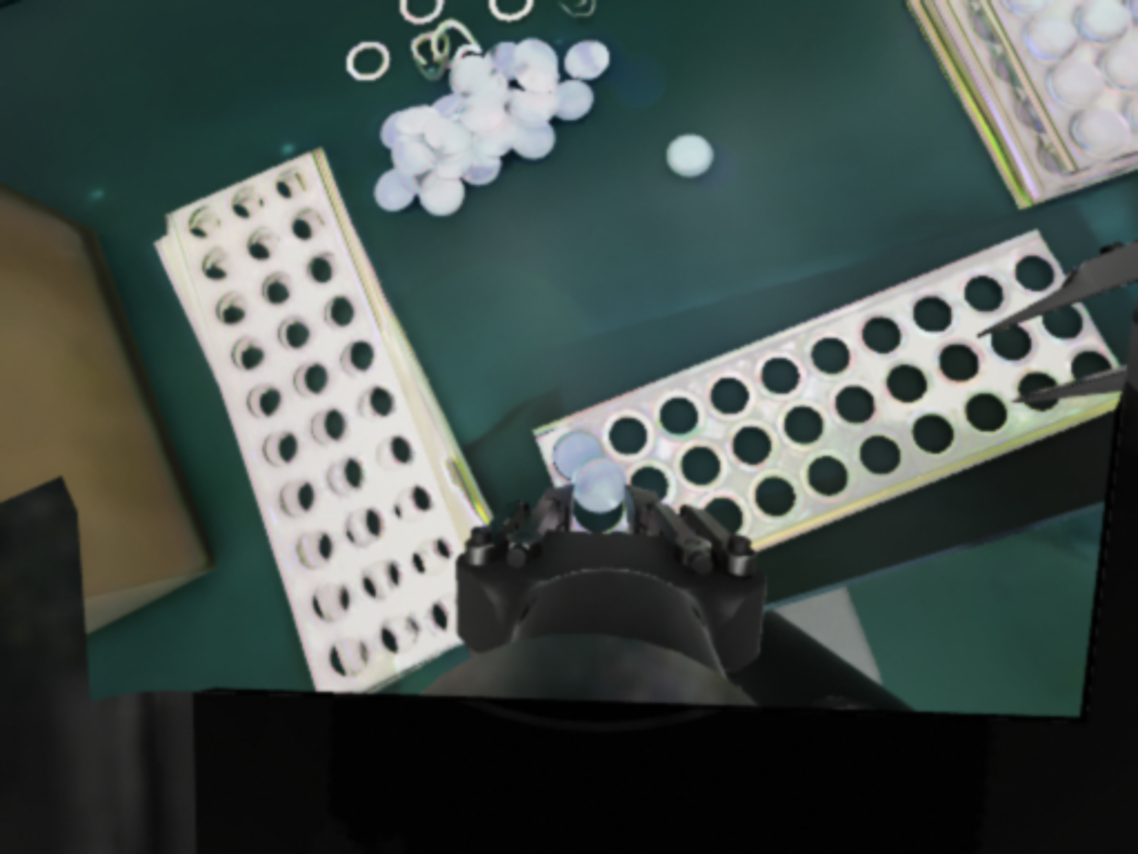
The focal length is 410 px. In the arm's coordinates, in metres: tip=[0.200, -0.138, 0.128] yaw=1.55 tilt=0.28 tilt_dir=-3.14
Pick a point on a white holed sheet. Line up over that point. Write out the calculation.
White holed sheet: at (663, 452)
Where the gripper would land: (598, 487)
Gap right in the image ≈ 0.041 m
Gap up in the image ≈ 0.024 m
Image right, in the arm's axes = (cos(yaw), sin(yaw)) = (cos(1.55), sin(1.55)) = (0.021, 1.000)
Image up, in the arm's axes = (-sin(yaw), cos(yaw)) = (-1.000, 0.021)
Move = gap right × image right + gap up × image up = 0.041 × (0.021, 1.000) + 0.024 × (-1.000, 0.021) = (-0.023, 0.042) m
New position = tip + move = (0.200, -0.138) + (-0.023, 0.042) = (0.177, -0.096) m
Distance to move = √((-0.023)² + 0.042²) = 0.048 m
Lined up to begin with (within 0.02 m)? 0.048 ≥ 0.02, so no
